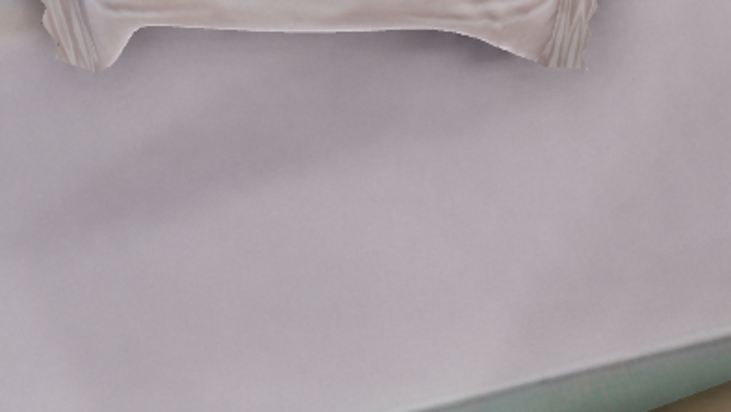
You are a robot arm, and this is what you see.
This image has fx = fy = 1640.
the spot at pixel (501, 10) camera depth ... 0.153m
the spot at pixel (453, 13) distance from lens ... 0.150m
range to the spot at pixel (101, 62) ... 0.171m
